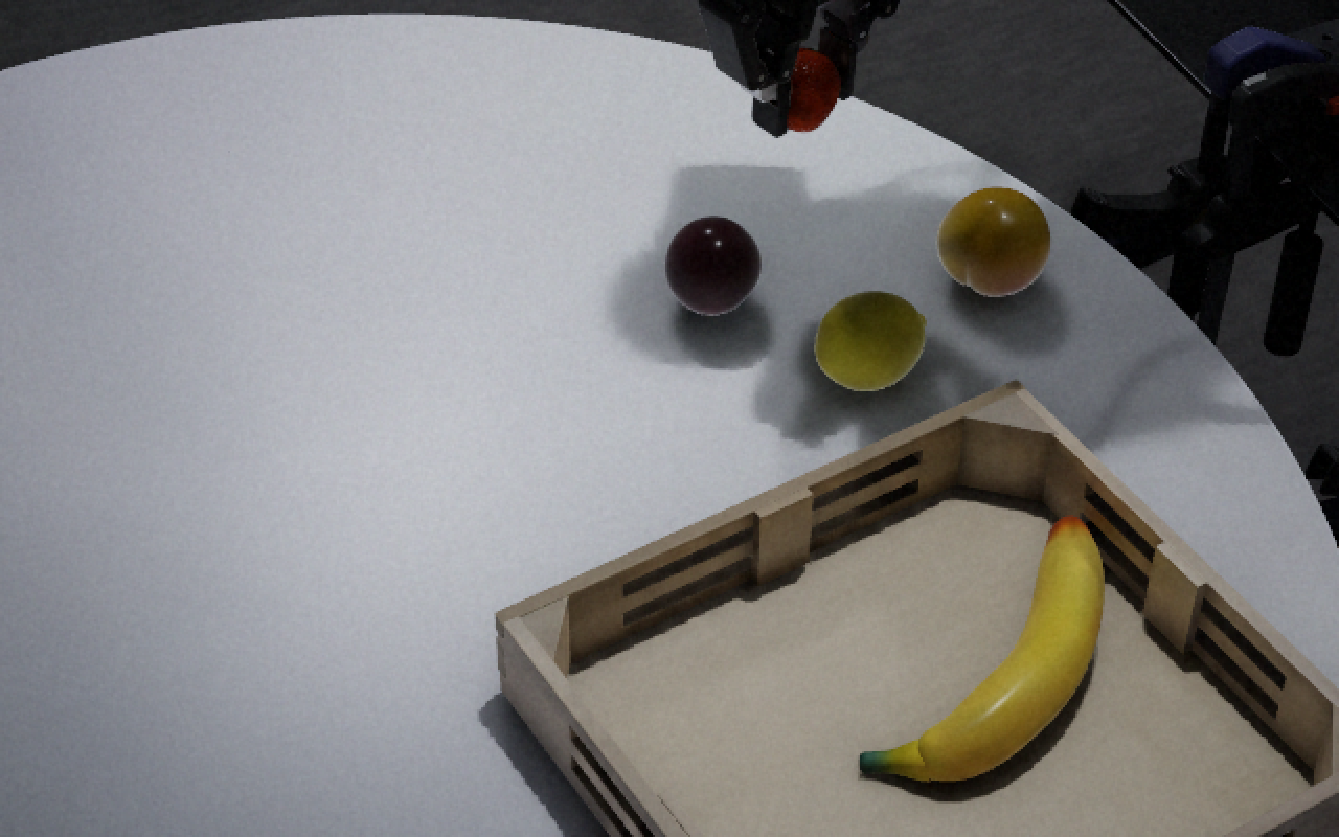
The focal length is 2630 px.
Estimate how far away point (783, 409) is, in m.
1.381
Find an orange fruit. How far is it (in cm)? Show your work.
Location: (1011, 227)
Endpoints: (945, 215), (1045, 265)
Size in pixels = √((1045 - 945)² + (265 - 215)²) = 112 px
Physical size ≈ 6.1 cm
Distance = focal length × physical size / size in pixels = 2630 × 6.1 / 112 = 143.2 cm
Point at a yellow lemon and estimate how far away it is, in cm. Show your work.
Location: (865, 360)
Endpoints: (846, 386), (893, 294)
Size in pixels = √((893 - 846)² + (386 - 294)²) = 103 px
Physical size ≈ 5.4 cm
Distance = focal length × physical size / size in pixels = 2630 × 5.4 / 103 = 137.9 cm
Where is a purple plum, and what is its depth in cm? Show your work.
Location: (718, 283)
Endpoints: (677, 299), (746, 230)
Size in pixels = √((746 - 677)² + (299 - 230)²) = 98 px
Physical size ≈ 5.2 cm
Distance = focal length × physical size / size in pixels = 2630 × 5.2 / 98 = 139.6 cm
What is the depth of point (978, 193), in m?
1.428
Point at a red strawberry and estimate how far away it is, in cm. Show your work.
Location: (808, 111)
Endpoints: (811, 131), (818, 50)
Size in pixels = √((818 - 811)² + (131 - 50)²) = 81 px
Physical size ≈ 4.5 cm
Distance = focal length × physical size / size in pixels = 2630 × 4.5 / 81 = 146.1 cm
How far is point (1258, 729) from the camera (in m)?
1.222
